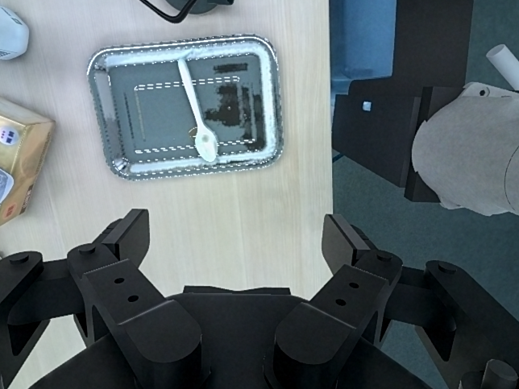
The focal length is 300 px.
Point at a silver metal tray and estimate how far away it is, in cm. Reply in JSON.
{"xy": [136, 105], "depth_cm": 43.4}
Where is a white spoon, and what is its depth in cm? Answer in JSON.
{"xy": [208, 142], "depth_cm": 44.8}
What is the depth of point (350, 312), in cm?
7.0
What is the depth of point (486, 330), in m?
0.073
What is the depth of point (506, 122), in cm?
33.9
